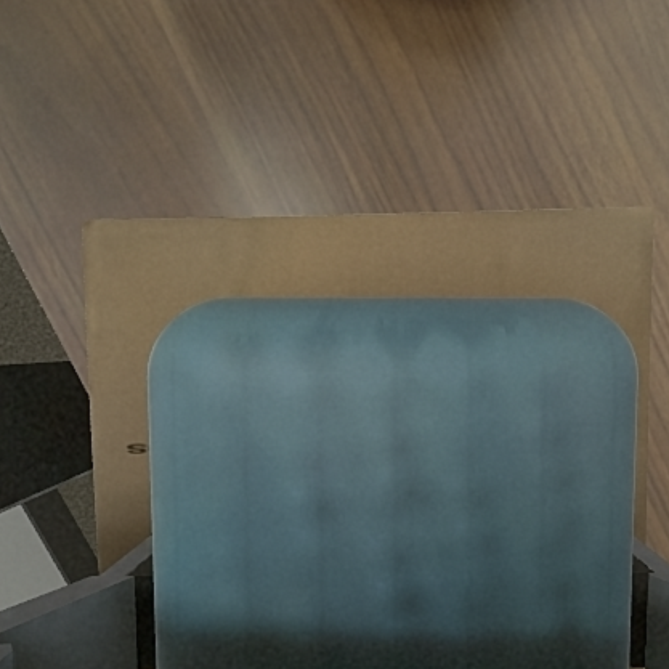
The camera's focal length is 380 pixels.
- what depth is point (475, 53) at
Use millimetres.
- 182 millimetres
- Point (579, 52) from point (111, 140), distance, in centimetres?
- 22.3 centimetres
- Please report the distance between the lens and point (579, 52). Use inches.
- 6.9 inches
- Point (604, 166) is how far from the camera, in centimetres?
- 17.1 centimetres
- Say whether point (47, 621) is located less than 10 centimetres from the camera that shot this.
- yes
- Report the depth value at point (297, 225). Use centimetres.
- 10.4 centimetres
